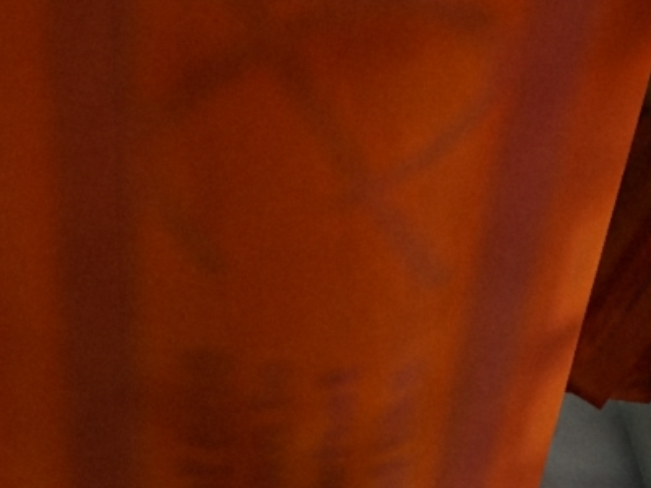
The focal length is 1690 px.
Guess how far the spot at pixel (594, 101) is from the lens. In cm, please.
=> 7.4 centimetres.
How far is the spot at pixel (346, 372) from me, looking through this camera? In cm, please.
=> 7.8 centimetres.
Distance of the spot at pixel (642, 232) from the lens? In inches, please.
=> 15.2 inches.
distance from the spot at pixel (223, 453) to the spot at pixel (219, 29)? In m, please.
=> 0.025 metres.
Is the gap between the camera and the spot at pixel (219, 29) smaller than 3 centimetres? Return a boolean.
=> False
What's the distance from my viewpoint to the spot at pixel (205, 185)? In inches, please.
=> 2.7 inches.
